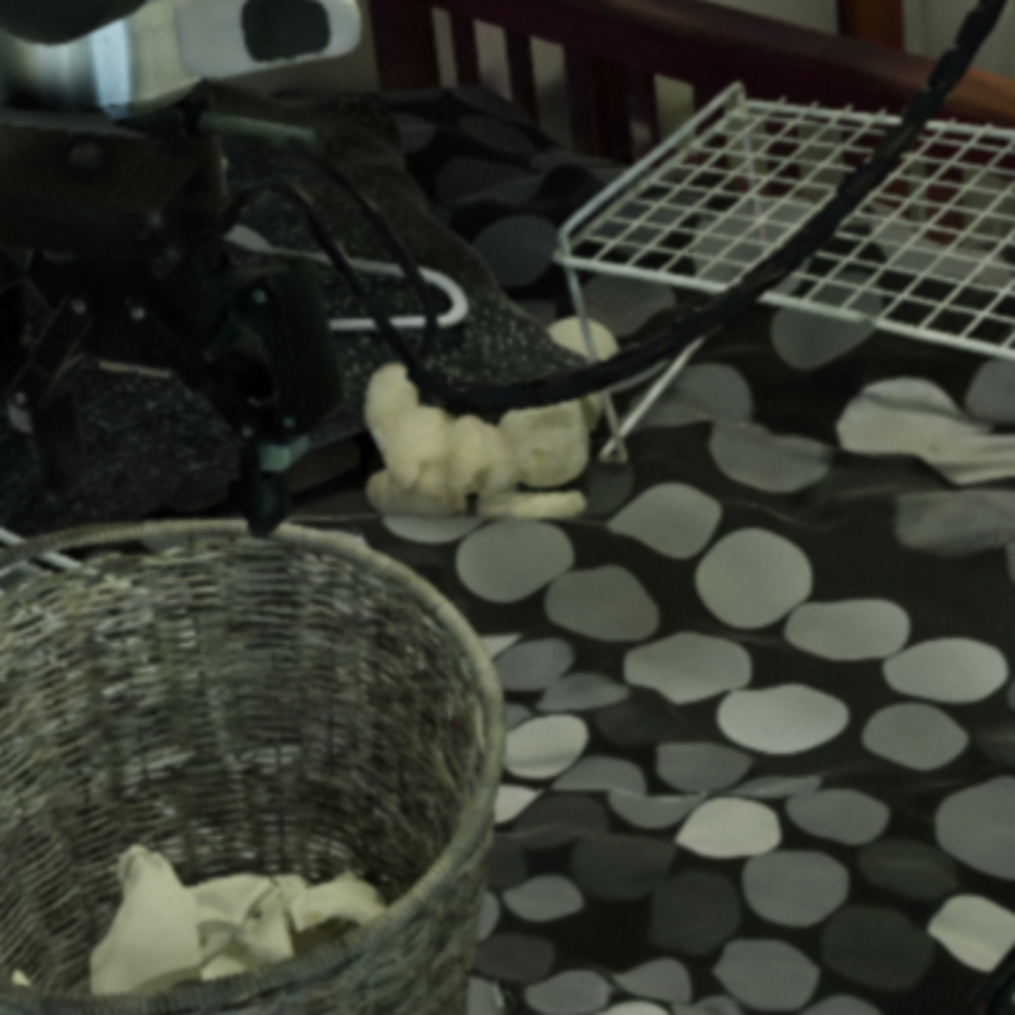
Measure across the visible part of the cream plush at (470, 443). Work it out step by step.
Actual size: about 15.0 cm
Edge pixels: (374, 440), (588, 448)
Size in the image = sqrt((588 - 374)^2 + (448 - 440)^2) = 214 px
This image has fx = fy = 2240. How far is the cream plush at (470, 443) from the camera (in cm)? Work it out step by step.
Distance from the camera = focal length * actual size / size in the image = 2240 * 15.0 / 214 = 157.0 cm
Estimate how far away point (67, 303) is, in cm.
80.3
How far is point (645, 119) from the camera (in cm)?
221.2
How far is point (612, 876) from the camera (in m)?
1.204
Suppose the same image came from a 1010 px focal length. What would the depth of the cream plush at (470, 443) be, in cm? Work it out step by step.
Distance from the camera = focal length * actual size / size in the image = 1010 * 15.0 / 214 = 70.8 cm
